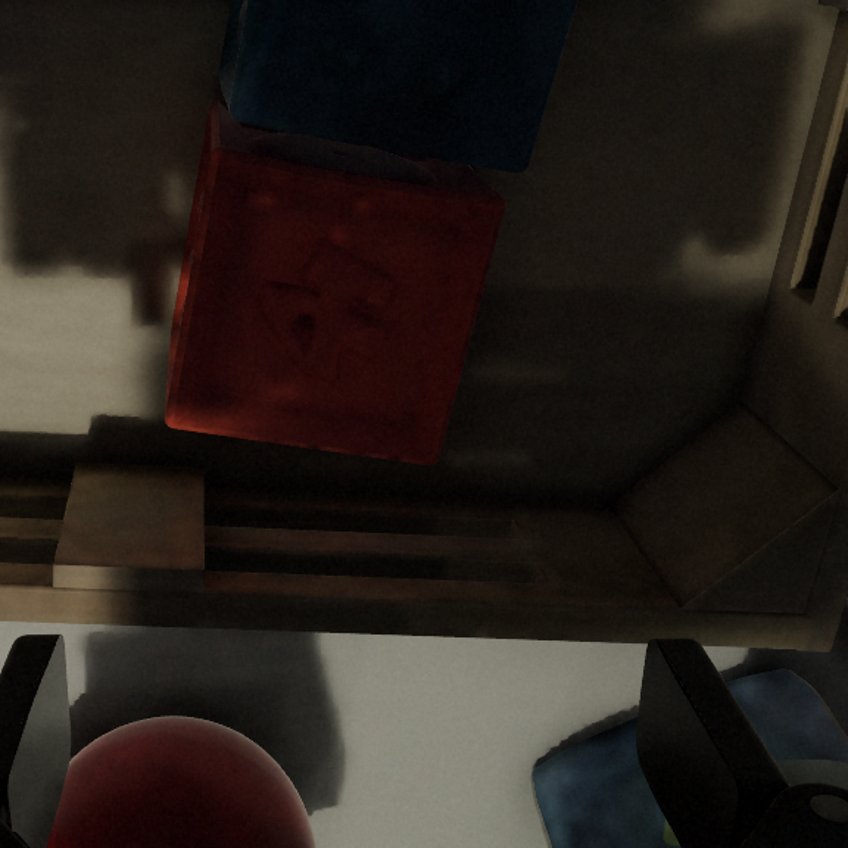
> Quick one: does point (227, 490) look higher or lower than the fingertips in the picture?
higher
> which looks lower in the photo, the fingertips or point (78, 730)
point (78, 730)
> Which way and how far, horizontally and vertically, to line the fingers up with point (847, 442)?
10.3 centimeters to the right, 1.1 centimeters up
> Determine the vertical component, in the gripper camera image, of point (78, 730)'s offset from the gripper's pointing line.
8.7 centimeters down
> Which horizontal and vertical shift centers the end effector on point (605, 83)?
5.8 centimeters to the right, 7.8 centimeters up
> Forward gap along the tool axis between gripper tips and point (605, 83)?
approx. 9.8 centimeters
